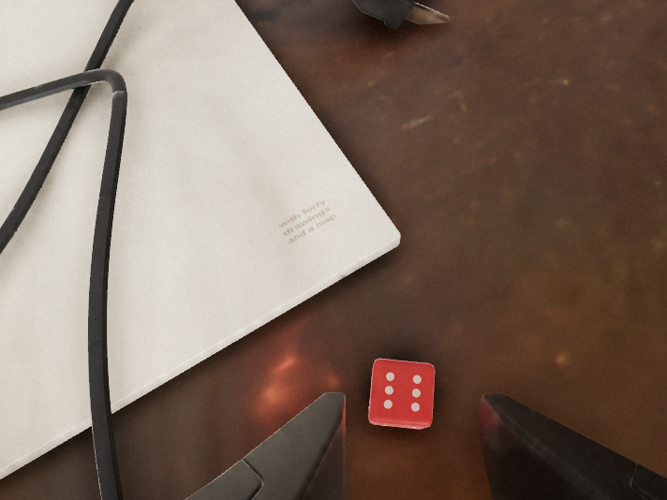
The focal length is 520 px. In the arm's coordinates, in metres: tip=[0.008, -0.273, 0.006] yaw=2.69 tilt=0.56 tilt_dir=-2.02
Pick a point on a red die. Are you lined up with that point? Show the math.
Red die: at (398, 400)
Where the gripper would land: (407, 422)
Offset right in the picture ≈ -0.002 m
Offset up in the picture ≈ 0.004 m
Picture right, in the arm's axes = (cos(yaw), sin(yaw)) = (cos(2.69), sin(2.69)) = (-0.900, 0.436)
Picture up, in the arm's axes = (-sin(yaw), cos(yaw)) = (-0.436, -0.900)
Move = offset right × picture right + offset up × picture up = -0.002 × (-0.900, 0.436) + 0.004 × (-0.436, -0.900) = (0.000, -0.004) m
Target = tip + move = (0.008, -0.273) + (0.000, -0.004) = (0.008, -0.277) m
Length of the move = √(0.000² + (-0.004)²) = 0.004 m
Lined up (within 0.02 m)? 0.004 < 0.02, so yes
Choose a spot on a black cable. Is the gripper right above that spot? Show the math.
Black cable: at (98, 307)
Where the gripper would land: (407, 422)
Offset right in the picture ≈ -0.065 m
Offset up in the picture ≈ 0.022 m
Picture right, in the arm's axes = (cos(yaw), sin(yaw)) = (cos(2.69), sin(2.69)) = (-0.900, 0.436)
Picture up, in the arm's axes = (-sin(yaw), cos(yaw)) = (-0.436, -0.900)
Move = offset right × picture right + offset up × picture up = -0.065 × (-0.900, 0.436) + 0.022 × (-0.436, -0.900) = (0.049, -0.048) m
Target = tip + move = (0.008, -0.273) + (0.049, -0.048) = (0.057, -0.321) m
Length of the move = √(0.049² + (-0.048)²) = 0.069 m
Lined up (within 0.02 m)? 0.069 ≥ 0.02, so no
